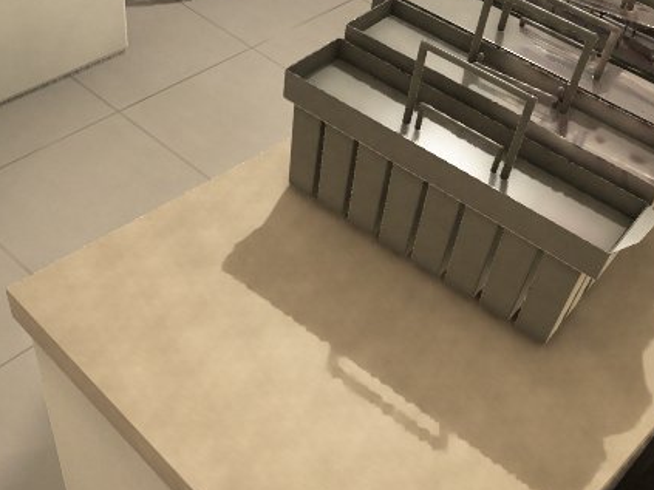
Prompt: How do point column 367, row 73 and point column 614, row 186 compare, which is closer to the camera?
Response: point column 614, row 186

Prompt: Which one's further back, point column 316, row 158 or point column 51, row 39?
Response: point column 51, row 39

Prompt: Could you estimate how far the long metal container at column 620, row 88 is from the camera?
Response: 40.3 in

Prompt: Given 22 in, is point column 456, row 207 nearer the camera than that? True or false?
Response: false

